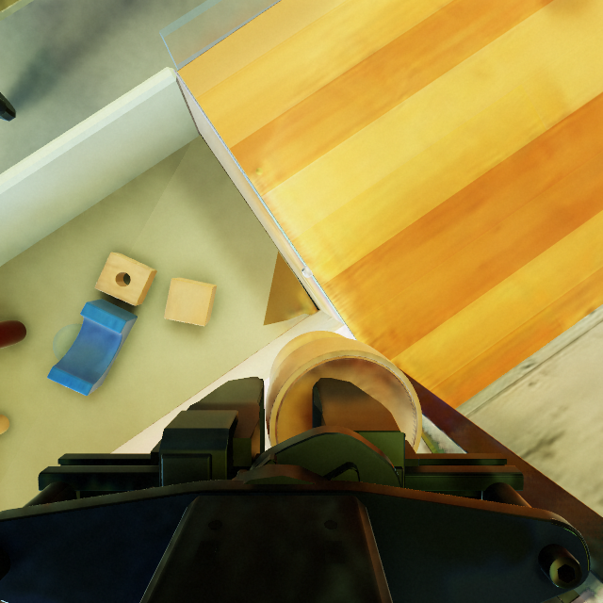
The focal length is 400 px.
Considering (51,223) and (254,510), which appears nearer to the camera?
(254,510)

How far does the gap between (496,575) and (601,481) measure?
12.0 centimetres

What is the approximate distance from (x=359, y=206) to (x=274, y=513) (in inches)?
7.56

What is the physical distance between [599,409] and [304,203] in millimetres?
173

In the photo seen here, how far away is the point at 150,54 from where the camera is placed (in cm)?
70.6

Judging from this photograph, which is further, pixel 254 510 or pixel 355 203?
pixel 355 203

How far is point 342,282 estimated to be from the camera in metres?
0.230

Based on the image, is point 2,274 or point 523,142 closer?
point 523,142

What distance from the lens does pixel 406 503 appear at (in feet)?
0.210

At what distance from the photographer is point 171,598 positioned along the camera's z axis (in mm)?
43

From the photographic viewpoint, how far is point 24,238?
27.6 centimetres

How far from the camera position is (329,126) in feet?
0.727

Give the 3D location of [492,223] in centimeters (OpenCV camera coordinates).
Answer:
(11.3, -4.6, 23.7)

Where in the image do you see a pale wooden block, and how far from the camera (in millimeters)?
(146,276), 288 millimeters

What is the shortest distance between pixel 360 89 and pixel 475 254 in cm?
11.5

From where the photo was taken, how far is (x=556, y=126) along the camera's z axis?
9.31 inches

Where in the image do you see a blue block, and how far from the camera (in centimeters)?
(102, 330), 29.0 centimeters

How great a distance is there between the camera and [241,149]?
0.217m

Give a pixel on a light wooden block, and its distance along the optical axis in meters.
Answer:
[185, 293], 0.280 meters

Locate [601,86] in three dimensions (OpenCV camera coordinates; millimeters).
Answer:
(178, -128, 238)
